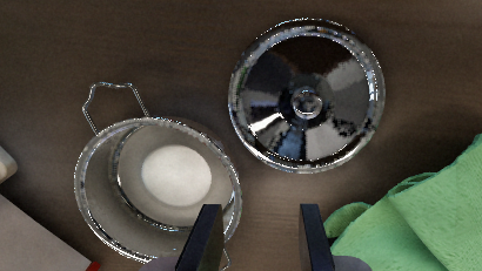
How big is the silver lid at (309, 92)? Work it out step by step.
Actual size ≈ 9.8 cm
Opposite edges: (250, 152), (363, 39)
Apparent size = √((363 − 250)² + (152 − 39)²) = 160 px
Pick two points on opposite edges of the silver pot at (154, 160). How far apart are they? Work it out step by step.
Actual size ≈ 9.5 cm
Opposite edges: (110, 247), (186, 118)
Apparent size = √((186 − 110)² + (247 − 118)²) = 150 px
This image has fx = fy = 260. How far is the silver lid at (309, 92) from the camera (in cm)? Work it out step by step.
Depth = focal length × actual size / apparent size = 260 × 9.8 / 160 = 15.9 cm
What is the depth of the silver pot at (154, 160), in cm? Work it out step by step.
Depth = focal length × actual size / apparent size = 260 × 9.5 / 150 = 16.5 cm
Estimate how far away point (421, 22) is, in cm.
15.5
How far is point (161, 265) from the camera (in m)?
0.081
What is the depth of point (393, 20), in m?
0.155
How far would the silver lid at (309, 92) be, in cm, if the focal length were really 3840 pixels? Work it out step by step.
Depth = focal length × actual size / apparent size = 3840 × 9.8 / 160 = 235.2 cm
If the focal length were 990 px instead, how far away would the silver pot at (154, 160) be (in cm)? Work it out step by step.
Depth = focal length × actual size / apparent size = 990 × 9.5 / 150 = 62.7 cm
